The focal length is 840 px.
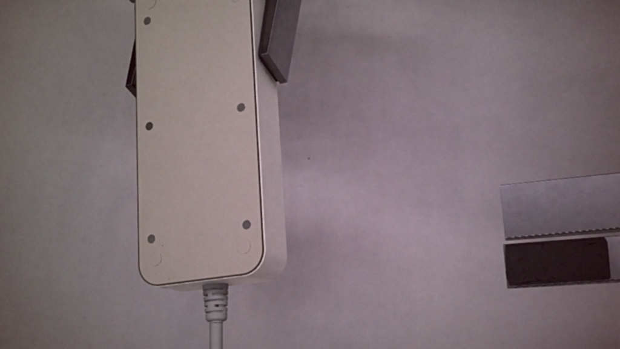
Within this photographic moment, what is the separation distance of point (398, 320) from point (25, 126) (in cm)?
31.7

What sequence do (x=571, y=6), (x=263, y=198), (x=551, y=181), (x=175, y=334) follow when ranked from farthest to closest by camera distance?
(x=571, y=6), (x=175, y=334), (x=263, y=198), (x=551, y=181)

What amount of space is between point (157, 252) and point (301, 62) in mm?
269

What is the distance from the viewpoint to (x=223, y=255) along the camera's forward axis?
397mm

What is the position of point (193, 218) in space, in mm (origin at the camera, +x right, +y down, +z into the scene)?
(-56, 21, 407)

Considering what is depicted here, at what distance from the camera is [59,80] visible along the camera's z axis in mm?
653

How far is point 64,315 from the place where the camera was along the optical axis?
0.605 meters

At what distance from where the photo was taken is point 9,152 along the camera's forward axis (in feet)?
2.102

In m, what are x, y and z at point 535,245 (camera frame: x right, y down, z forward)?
(0.119, 0.038, 0.448)

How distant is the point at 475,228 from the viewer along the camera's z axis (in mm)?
597

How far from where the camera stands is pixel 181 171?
1.362 ft

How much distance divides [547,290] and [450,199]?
0.092 m

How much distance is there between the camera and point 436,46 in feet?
2.082

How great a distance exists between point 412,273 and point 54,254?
0.260 m

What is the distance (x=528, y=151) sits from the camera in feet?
1.996

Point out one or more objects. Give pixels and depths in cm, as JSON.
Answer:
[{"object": "white power strip", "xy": [232, 113], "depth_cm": 41.1}, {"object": "grey power cord", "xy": [217, 340], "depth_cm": 40.2}]

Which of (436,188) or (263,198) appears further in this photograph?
(436,188)

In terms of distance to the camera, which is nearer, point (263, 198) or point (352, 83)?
point (263, 198)
